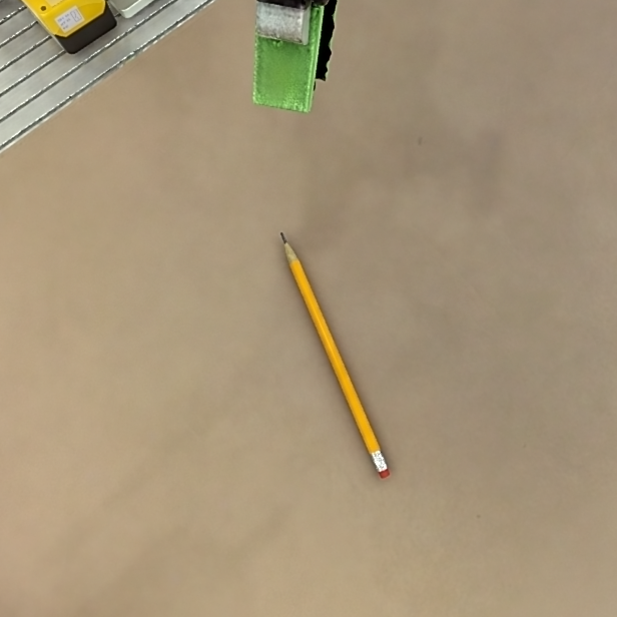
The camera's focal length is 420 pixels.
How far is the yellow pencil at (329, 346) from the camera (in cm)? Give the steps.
Physical span ≈ 18.3 cm
Edges: (281, 232), (386, 477)
Apparent span = √((386 − 281)² + (477 − 232)²) = 267 px
Distance from the camera = focal length × physical span ÷ apparent span = 420 × 18.3 ÷ 267 = 28.8 cm
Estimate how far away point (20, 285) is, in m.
0.314
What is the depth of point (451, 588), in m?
0.264
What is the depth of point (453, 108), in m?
0.351
